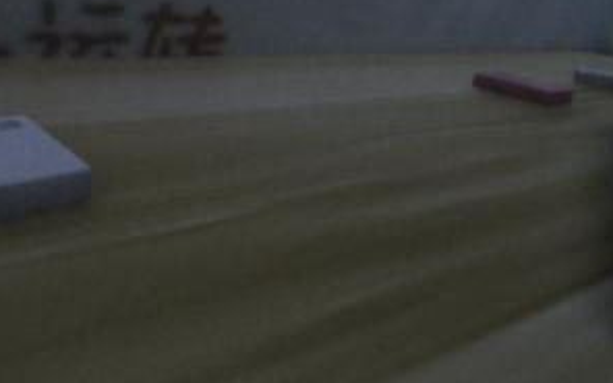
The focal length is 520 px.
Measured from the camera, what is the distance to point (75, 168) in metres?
0.112

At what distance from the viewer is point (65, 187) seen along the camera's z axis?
0.364ft

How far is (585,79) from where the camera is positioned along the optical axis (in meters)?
0.377

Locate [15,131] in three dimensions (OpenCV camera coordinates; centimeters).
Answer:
(-7.9, -1.5, 12.6)

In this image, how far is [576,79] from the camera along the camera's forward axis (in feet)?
1.243

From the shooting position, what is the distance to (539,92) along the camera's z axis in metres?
0.294

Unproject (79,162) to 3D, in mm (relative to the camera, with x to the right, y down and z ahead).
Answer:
(-55, -6, 115)

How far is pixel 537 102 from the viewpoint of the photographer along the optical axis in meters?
0.296

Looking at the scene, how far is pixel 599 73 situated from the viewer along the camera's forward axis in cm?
37.5

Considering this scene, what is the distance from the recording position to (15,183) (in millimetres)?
102

